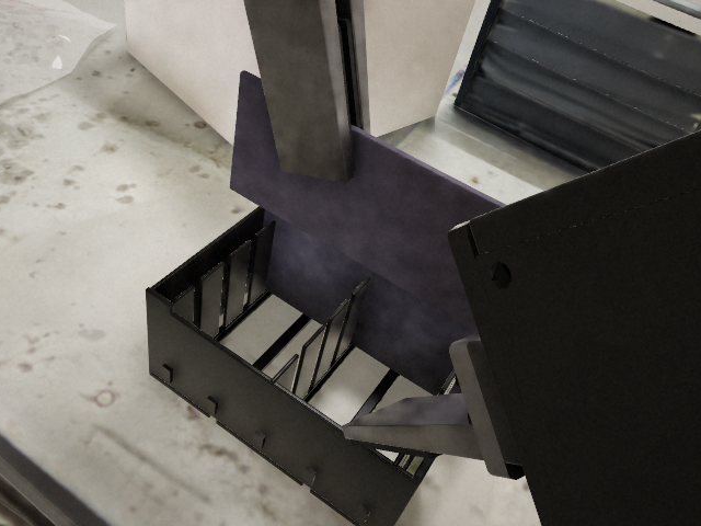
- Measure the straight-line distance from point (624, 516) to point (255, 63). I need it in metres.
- About 0.274 metres apart.
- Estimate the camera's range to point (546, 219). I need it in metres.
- Somewhere near 0.090 metres.
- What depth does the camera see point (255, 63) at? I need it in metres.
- Point (255, 63) sits about 0.312 metres away.
